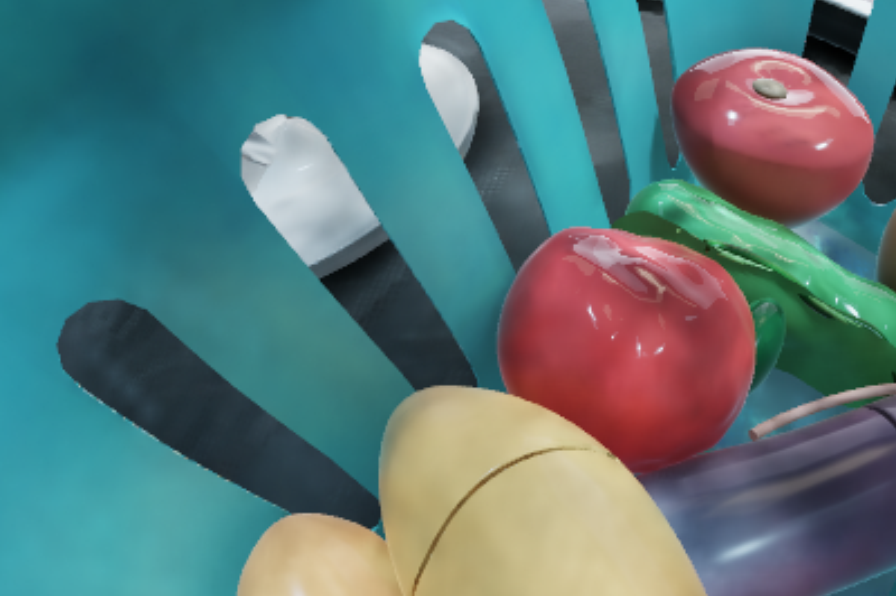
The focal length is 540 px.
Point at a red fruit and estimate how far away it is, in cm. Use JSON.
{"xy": [619, 303], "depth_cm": 7.6}
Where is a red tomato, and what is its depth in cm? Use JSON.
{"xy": [756, 149], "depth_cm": 9.7}
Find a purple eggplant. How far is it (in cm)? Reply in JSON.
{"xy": [863, 518], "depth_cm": 6.9}
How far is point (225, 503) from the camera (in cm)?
7.9
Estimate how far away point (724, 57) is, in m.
0.11
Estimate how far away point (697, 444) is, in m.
0.08
